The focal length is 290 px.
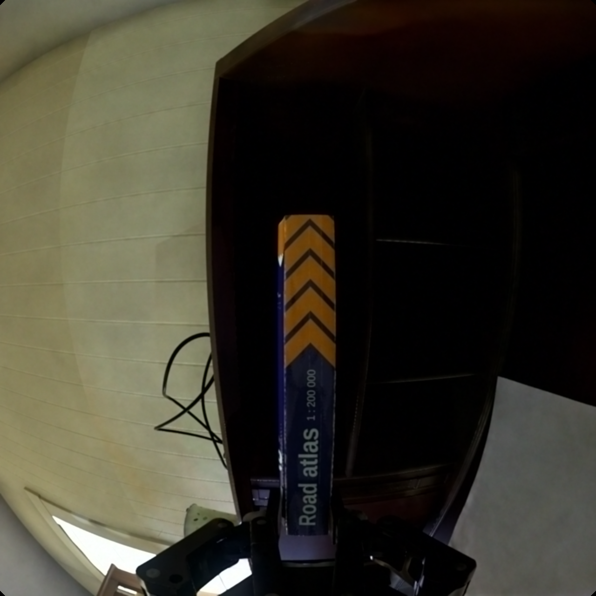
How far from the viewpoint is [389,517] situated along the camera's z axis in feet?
0.364

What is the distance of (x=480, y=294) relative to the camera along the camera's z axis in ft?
0.806

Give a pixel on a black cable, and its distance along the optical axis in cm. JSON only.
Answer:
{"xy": [180, 414], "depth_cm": 25.3}

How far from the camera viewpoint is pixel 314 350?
142 millimetres

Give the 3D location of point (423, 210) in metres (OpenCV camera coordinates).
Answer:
(0.179, -0.124, 0.370)

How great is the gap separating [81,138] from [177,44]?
28.3 cm

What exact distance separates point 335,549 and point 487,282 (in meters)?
0.387

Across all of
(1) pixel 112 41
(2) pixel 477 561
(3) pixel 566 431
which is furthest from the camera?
(1) pixel 112 41

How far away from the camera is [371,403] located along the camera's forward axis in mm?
390

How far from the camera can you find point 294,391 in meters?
0.141

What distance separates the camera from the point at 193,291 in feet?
1.636

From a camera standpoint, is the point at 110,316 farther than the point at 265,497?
Yes

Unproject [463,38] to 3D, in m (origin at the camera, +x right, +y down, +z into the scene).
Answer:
(0.096, -0.150, 0.098)

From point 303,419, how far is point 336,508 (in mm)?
58

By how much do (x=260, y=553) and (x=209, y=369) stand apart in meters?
0.475

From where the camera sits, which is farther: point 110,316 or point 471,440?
point 110,316

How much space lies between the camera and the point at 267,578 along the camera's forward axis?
0.226 feet

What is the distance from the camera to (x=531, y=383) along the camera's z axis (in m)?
0.171
